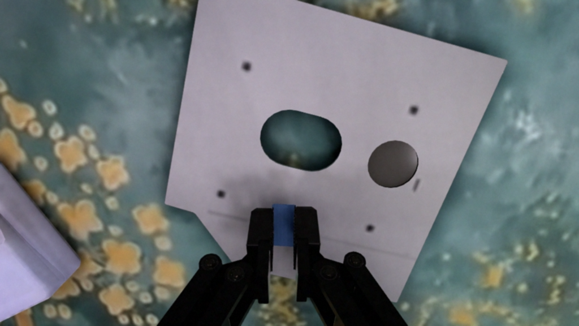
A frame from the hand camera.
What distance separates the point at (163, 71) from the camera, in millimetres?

156 mm.

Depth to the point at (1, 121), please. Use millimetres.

164 mm.

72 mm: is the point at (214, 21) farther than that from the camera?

Yes.

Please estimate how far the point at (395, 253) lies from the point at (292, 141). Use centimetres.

7.6 cm.

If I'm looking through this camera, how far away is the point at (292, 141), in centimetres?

16.7 cm.

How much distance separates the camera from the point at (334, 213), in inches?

6.5 in.

